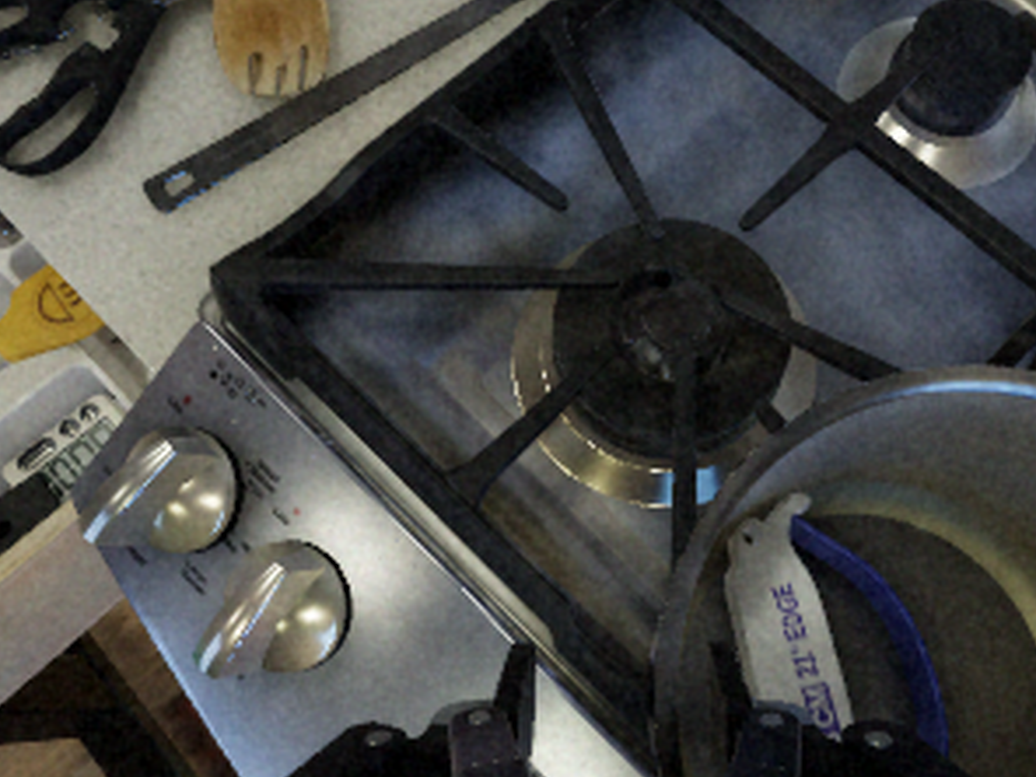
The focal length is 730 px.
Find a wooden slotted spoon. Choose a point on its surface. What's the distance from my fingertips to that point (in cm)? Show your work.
Where the fingertips would meet: at (623, 677), depth ≈ 19.2 cm
Wooden slotted spoon: at (246, 8), depth ≈ 38.5 cm
Ahead = object depth − fingertip depth = 38.5 − 19.2 = 19.3 cm
Right of the fingertips ≈ -19.7 cm
Down from the fingertips ≈ -30.2 cm
Distance = √(ahead² + right² + down²) = √(19.3² + (-19.7)² + (-30.2)²) = 40.9 cm
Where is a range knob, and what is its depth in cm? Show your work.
Pixel: (155, 498)
Edge pixels: (161, 427), (161, 552)
Size in pixels = 552 − 427 = 125 px
Real size ≈ 5.1 cm
Distance = focal length × real size ÷ size in pixels = 730 × 5.1 ÷ 125 = 29.8 cm
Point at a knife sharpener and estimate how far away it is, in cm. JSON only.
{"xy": [775, 586], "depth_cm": 25.5}
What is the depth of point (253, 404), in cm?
30.6
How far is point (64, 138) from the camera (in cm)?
36.9
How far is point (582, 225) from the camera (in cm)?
39.5
